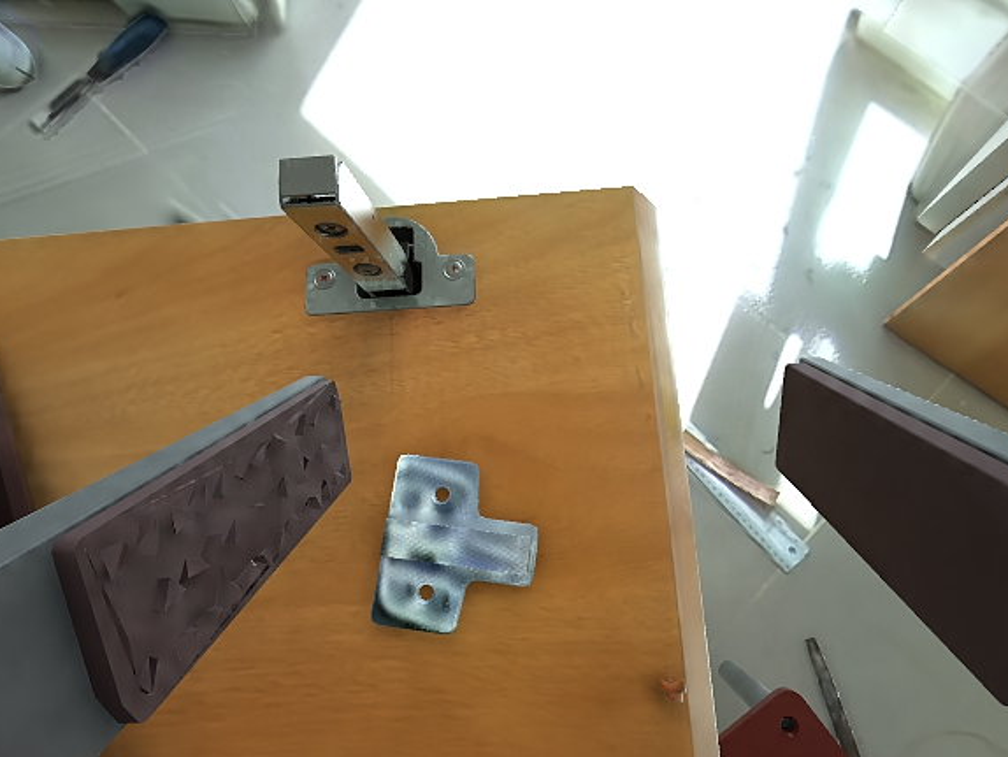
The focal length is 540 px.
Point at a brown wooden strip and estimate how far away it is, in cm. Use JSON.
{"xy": [738, 480], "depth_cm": 64.6}
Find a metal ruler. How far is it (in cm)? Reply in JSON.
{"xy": [703, 476], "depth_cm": 65.0}
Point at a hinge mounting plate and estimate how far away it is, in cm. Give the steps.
Location: (501, 550)
Endpoints: (446, 633), (472, 462)
Size in pixels = √((472 - 446)² + (633 - 462)²) = 173 px
Physical size ≈ 5.5 cm
Depth = focal length × physical size / size in pixels = 540 × 5.5 / 173 = 17.2 cm
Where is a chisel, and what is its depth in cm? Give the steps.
Location: (120, 55)
Endpoints: (43, 131), (157, 17)
Size in pixels = √((157 - 43)² + (131 - 17)²) = 161 px
Physical size ≈ 23.0 cm
Depth = focal length × physical size / size in pixels = 540 × 23.0 / 161 = 77.1 cm
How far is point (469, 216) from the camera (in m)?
0.203
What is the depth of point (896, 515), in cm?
6.2
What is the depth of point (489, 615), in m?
0.176
